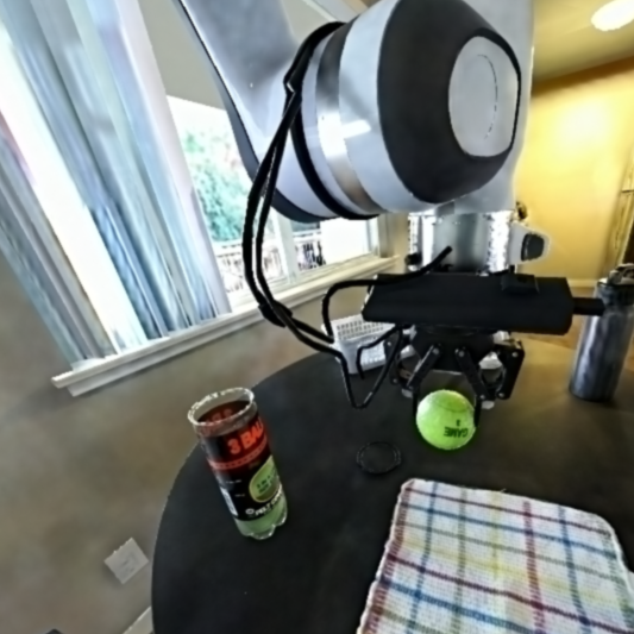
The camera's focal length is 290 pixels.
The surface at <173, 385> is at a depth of 1009 mm.
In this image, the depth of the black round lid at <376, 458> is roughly 498 mm.
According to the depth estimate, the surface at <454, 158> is 146 mm from the camera.
